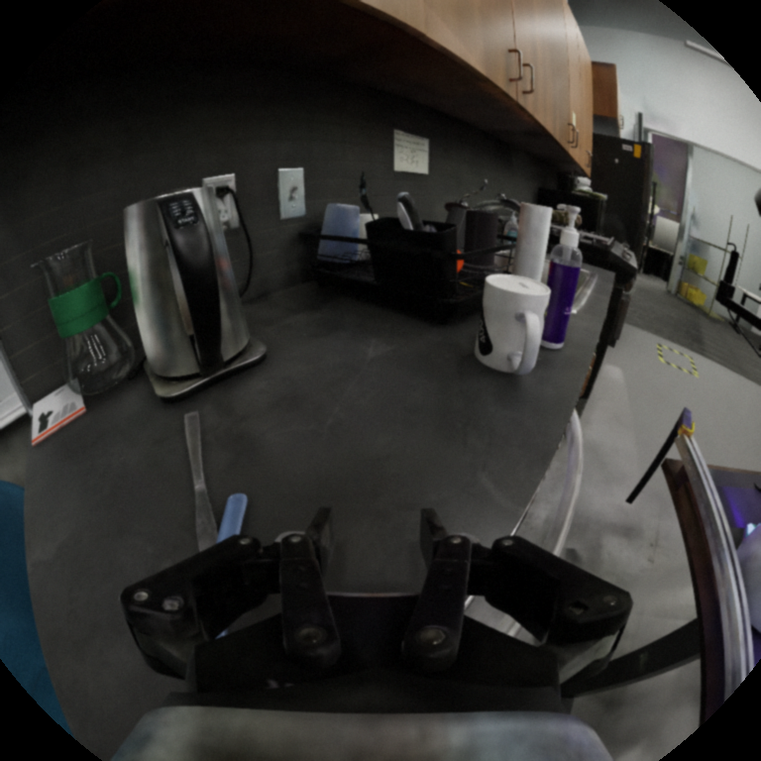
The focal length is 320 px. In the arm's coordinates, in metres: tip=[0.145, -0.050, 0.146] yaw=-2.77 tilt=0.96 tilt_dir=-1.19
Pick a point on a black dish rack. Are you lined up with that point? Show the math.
Black dish rack: at (394, 247)
Spot straight below the gripper: (378, 571)
Gap right in the image ≈ 0.024 m
Gap up in the image ≈ 0.410 m
Image right, in the arm's axes = (cos(yaw), sin(yaw)) = (cos(-2.77), sin(-2.77)) = (-0.932, -0.363)
Image up, in the arm's axes = (-sin(yaw), cos(yaw)) = (0.363, -0.932)
Move = gap right × image right + gap up × image up = 0.024 × (-0.932, -0.363) + 0.410 × (0.363, -0.932) = (0.126, -0.391) m
Target = tip + move = (0.145, -0.050) + (0.126, -0.391) = (0.271, -0.441) m
Length of the move = √(0.126² + (-0.391)²) = 0.411 m
Lined up (within 0.02 m)? 0.411 ≥ 0.02, so no
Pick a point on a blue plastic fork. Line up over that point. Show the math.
Blue plastic fork: at (235, 507)
Spot straight below the gripper: (378, 571)
Gap right in the image ≈ -0.112 m
Gap up in the image ≈ 0.044 m
Image right, in the arm's axes = (cos(yaw), sin(yaw)) = (cos(-2.77), sin(-2.77)) = (-0.932, -0.363)
Image up, in the arm's axes = (-sin(yaw), cos(yaw)) = (0.363, -0.932)
Move = gap right × image right + gap up × image up = -0.112 × (-0.932, -0.363) + 0.044 × (0.363, -0.932) = (0.120, 0.000) m
Target = tip + move = (0.145, -0.050) + (0.120, 0.000) = (0.265, -0.050) m
Length of the move = √(0.120² + 0.000²) = 0.120 m
Already lined up (within 0.02 m)? 0.120 ≥ 0.02, so no
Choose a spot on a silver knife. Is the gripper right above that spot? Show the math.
Silver knife: at (210, 528)
Spot straight below the gripper: (378, 571)
Gap right in the image ≈ -0.127 m
Gap up in the image ≈ 0.021 m
Image right, in the arm's axes = (cos(yaw), sin(yaw)) = (cos(-2.77), sin(-2.77)) = (-0.932, -0.363)
Image up, in the arm's axes = (-sin(yaw), cos(yaw)) = (0.363, -0.932)
Move = gap right × image right + gap up × image up = -0.127 × (-0.932, -0.363) + 0.021 × (0.363, -0.932) = (0.126, 0.027) m
Target = tip + move = (0.145, -0.050) + (0.126, 0.027) = (0.271, -0.023) m
Length of the move = √(0.126² + 0.027²) = 0.129 m
Lined up (within 0.02 m)? 0.129 ≥ 0.02, so no
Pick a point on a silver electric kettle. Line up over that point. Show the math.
Silver electric kettle: at (182, 224)
Spot straight below the gripper: (378, 571)
Gap right in the image ≈ -0.177 m
Gap up in the image ≈ 0.186 m
Image right, in the arm's axes = (cos(yaw), sin(yaw)) = (cos(-2.77), sin(-2.77)) = (-0.932, -0.363)
Image up, in the arm's axes = (-sin(yaw), cos(yaw)) = (0.363, -0.932)
Move = gap right × image right + gap up × image up = -0.177 × (-0.932, -0.363) + 0.186 × (0.363, -0.932) = (0.232, -0.109) m
Target = tip + move = (0.145, -0.050) + (0.232, -0.109) = (0.377, -0.159) m
Length of the move = √(0.232² + (-0.109)²) = 0.256 m
Already lined up (within 0.02 m)? 0.256 ≥ 0.02, so no
